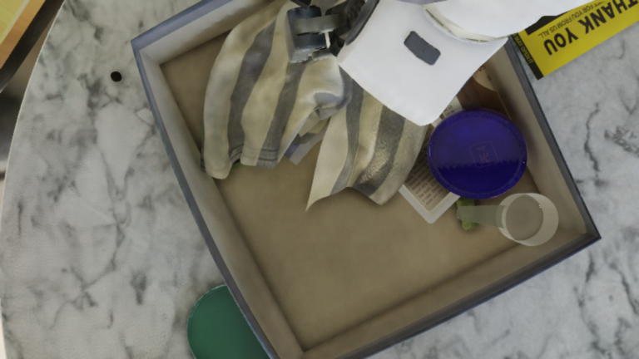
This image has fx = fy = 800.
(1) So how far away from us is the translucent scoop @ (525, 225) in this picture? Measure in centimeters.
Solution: 73.6 cm
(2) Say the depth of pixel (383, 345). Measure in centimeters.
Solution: 62.8 cm
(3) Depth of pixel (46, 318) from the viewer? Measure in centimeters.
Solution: 74.7 cm
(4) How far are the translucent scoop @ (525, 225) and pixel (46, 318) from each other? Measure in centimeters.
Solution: 45.5 cm
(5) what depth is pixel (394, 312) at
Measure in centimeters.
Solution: 72.2 cm
